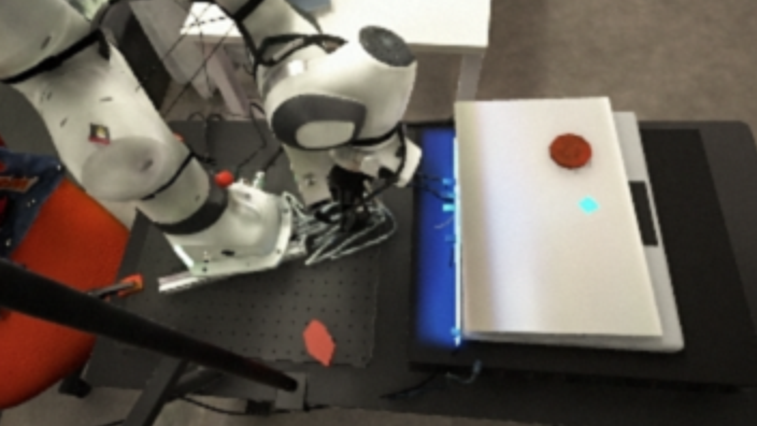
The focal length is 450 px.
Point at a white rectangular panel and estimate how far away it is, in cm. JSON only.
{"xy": [562, 246], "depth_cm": 65.2}
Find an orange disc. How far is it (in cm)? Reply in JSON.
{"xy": [564, 153], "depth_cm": 70.6}
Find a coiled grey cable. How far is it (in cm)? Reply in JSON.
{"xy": [323, 239], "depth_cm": 82.4}
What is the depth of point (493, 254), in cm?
65.8
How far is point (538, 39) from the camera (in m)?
1.971
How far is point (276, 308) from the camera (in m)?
0.791
